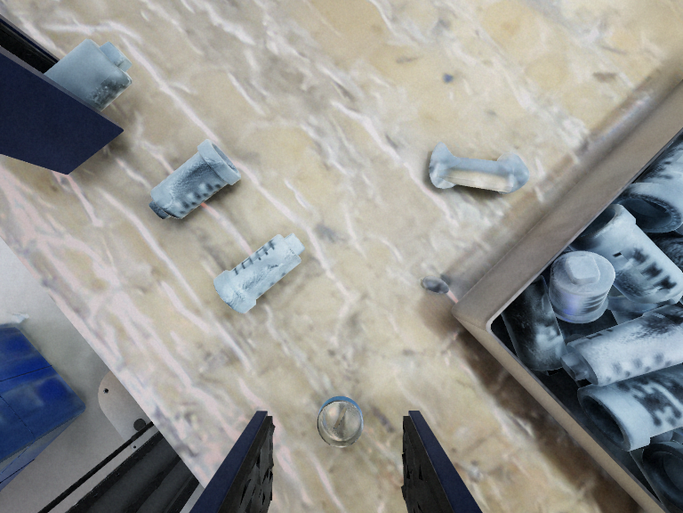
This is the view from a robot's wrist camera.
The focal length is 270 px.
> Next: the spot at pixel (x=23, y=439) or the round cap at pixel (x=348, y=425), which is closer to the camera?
the round cap at pixel (x=348, y=425)
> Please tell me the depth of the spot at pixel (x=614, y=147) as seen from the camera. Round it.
roughly 0.11 metres
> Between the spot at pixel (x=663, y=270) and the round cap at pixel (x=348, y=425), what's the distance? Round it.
roughly 0.11 metres
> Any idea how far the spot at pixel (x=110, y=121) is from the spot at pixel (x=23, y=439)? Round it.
roughly 1.29 metres
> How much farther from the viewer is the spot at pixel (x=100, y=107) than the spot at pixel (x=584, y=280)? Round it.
roughly 0.02 metres
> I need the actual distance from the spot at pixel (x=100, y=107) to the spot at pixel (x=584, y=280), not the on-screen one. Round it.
roughly 0.17 metres
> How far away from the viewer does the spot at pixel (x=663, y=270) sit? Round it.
roughly 0.08 metres
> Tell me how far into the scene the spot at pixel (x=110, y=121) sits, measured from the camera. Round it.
roughly 0.09 metres
